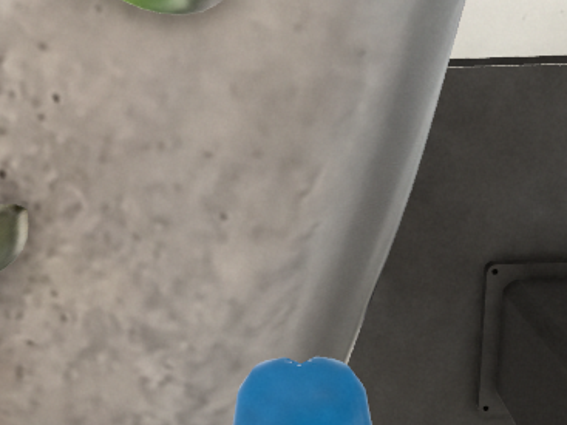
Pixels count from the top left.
How far back from the lens is the surface at x=413, y=200 in centimeters?
=> 71.0
How far off is the surface at x=305, y=401 from whoever took this picture in centimeters?
=> 9.4
is the surface at x=16, y=23 further away than 32 cm from cam
Yes or no?
=> no
